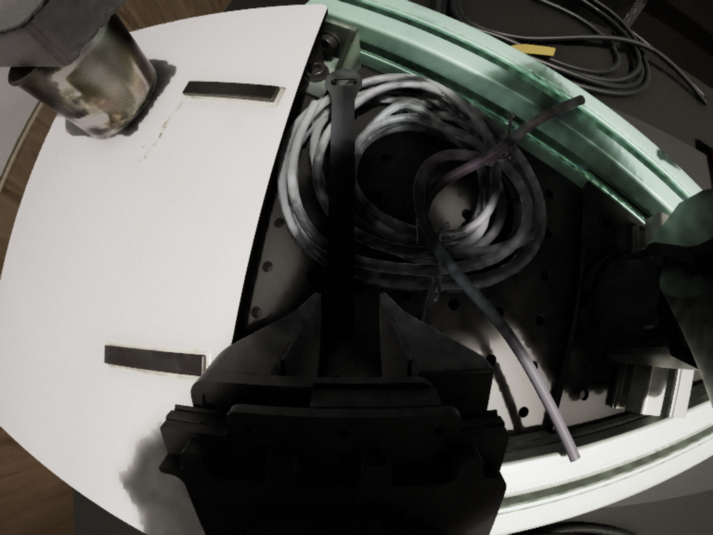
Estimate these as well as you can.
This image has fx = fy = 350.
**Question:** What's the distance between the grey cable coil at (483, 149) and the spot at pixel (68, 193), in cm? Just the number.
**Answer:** 24.2

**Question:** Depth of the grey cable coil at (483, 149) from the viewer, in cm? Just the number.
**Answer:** 17.3

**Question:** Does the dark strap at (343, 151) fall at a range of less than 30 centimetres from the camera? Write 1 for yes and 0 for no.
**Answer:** 1

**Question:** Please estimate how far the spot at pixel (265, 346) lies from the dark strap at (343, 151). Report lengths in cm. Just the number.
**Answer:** 11.3

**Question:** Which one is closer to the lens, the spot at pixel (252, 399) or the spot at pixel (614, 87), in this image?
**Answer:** spot at pixel (252, 399)

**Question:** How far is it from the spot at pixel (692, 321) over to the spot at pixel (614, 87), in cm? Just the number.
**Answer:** 24.4

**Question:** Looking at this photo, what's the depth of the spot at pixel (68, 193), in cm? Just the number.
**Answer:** 15.9

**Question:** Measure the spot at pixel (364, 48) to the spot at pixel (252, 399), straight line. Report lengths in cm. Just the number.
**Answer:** 21.1

